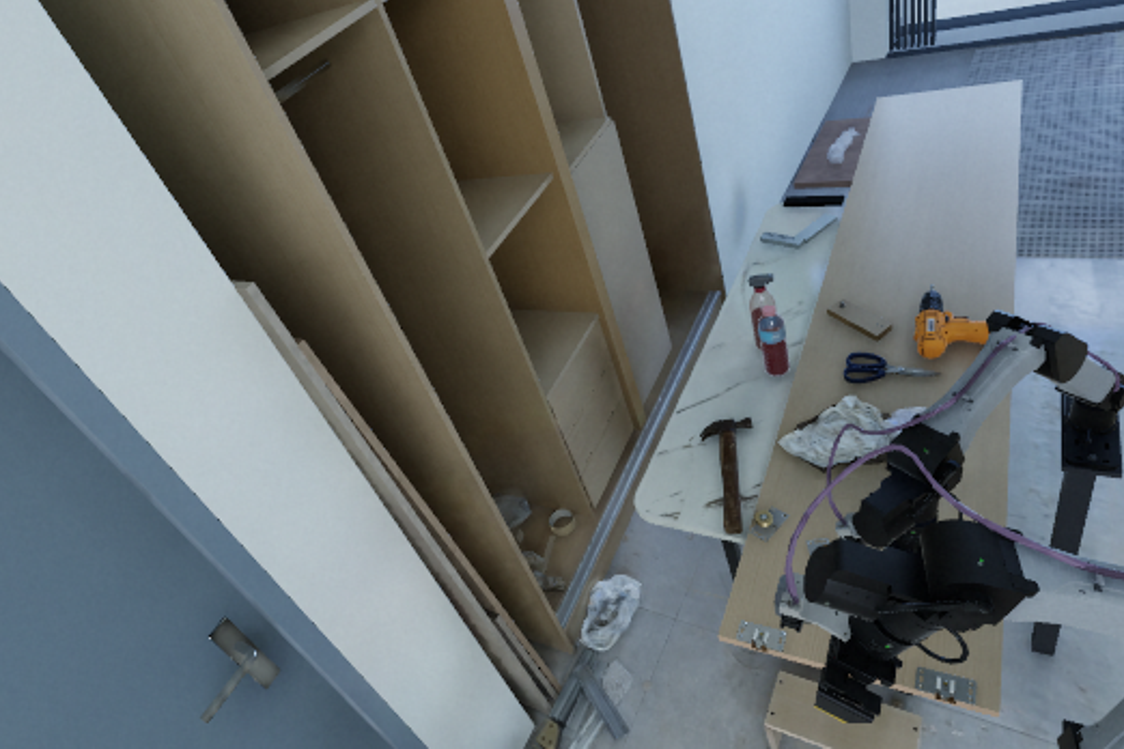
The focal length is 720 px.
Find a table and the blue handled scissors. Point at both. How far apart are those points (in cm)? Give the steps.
Table: pixel (672, 483), depth ≈ 151.0 cm
Blue handled scissors: pixel (931, 373), depth ≈ 146.1 cm
Difference across the image ≈ 56.2 cm
Depth difference = 151.0 - 146.1 = 4.9 cm
Distance = √(difference across the image² + depth difference²) = √(56.2² + 4.9²) = 56.4 cm
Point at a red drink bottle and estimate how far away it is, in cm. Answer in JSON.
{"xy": [769, 328], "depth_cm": 154.6}
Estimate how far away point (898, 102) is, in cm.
233.1
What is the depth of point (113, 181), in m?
0.944
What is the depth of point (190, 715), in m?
1.162
